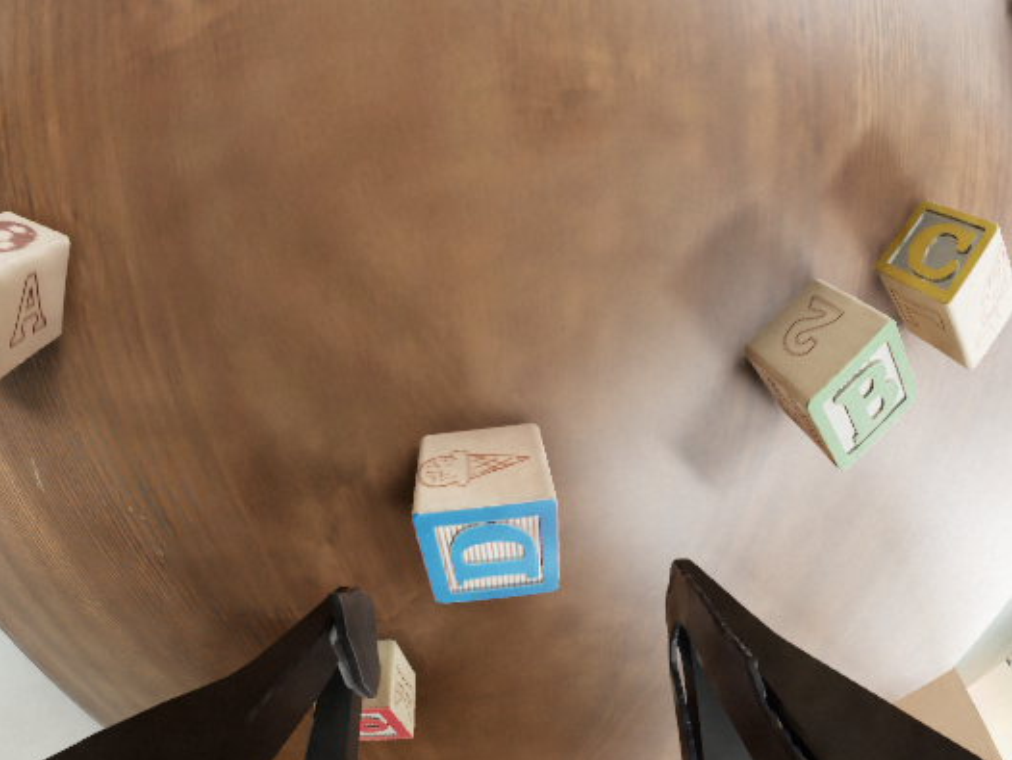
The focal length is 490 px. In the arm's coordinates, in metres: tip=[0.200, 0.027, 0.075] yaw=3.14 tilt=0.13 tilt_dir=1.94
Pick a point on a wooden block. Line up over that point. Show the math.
Wooden block: pixel (959, 274)
Where the gripper would land: (507, 558)
Error right in the image ≈ 0.115 m
Error up in the image ≈ 0.063 m
Image right, in the arm's axes = (cos(yaw), sin(yaw)) = (cos(3.14), sin(3.14)) = (-1.000, 0.002)
Image up, in the arm's axes = (-sin(yaw), cos(yaw)) = (-0.002, -1.000)
Move = error right * image right + error up * image up = 0.115 * (-1.000, 0.002) + 0.063 * (-0.002, -1.000) = (-0.115, -0.063) m
Target = tip + move = (0.200, 0.027) + (-0.115, -0.063) = (0.085, -0.036) m
Distance to move = sqrt((-0.115)^2 + (-0.063)^2) = 0.131 m
Lined up before the move (within 0.02 m)? 0.131 >= 0.02, so no
